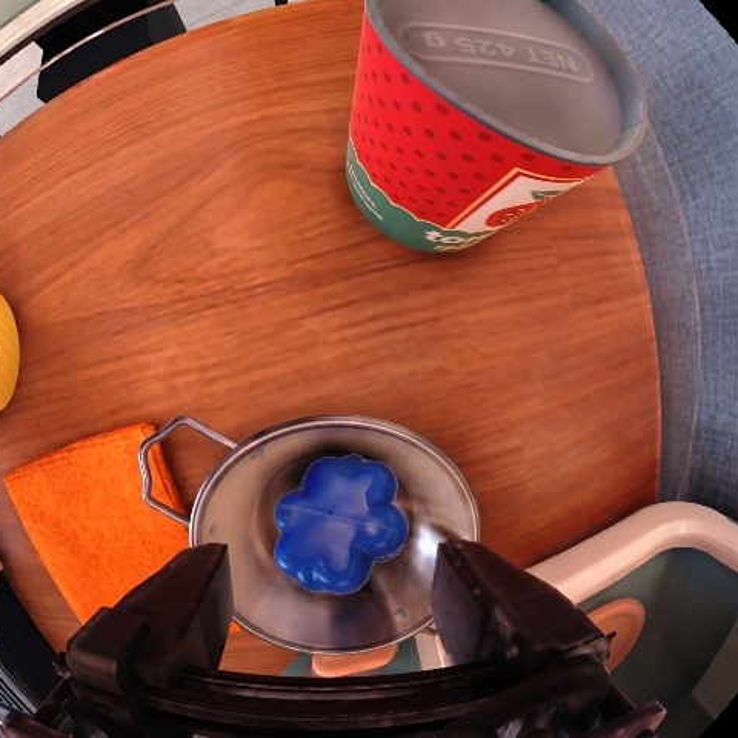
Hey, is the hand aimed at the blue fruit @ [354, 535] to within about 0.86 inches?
Yes
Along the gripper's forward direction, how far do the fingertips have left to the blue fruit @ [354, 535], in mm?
It's 13 millimetres.
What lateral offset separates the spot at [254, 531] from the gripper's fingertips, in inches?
For the spot at [254, 531]: 1.1 inches left.
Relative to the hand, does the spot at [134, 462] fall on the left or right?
Left, that's it.
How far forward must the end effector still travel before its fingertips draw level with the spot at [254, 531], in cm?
The spot at [254, 531] is 4.6 centimetres ahead.
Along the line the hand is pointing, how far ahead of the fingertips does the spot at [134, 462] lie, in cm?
About 4.2 centimetres along the axis.
